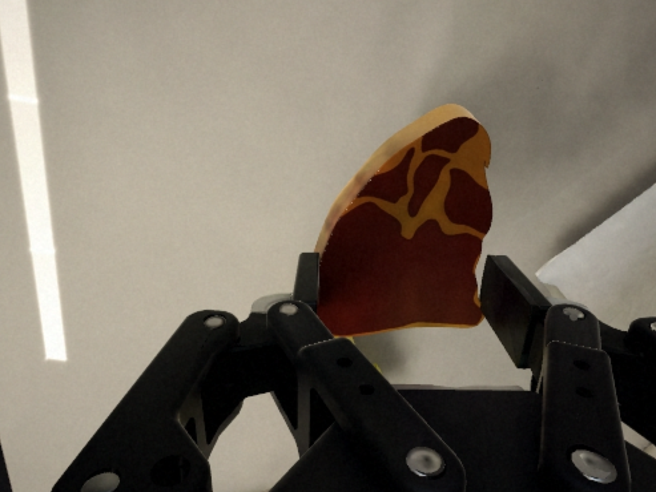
<question>Depth to point (12, 84), please.</question>
<answer>18.5 centimetres</answer>
<question>How far from the camera would you say point (411, 258) is?</question>
<answer>15.5 centimetres</answer>
<question>Tell me the depth offset from point (273, 326) to point (612, 49).</question>
<answer>7.1 centimetres</answer>
<question>Give me the direct distance from point (12, 84) to point (599, 400).</question>
<answer>22.5 centimetres</answer>
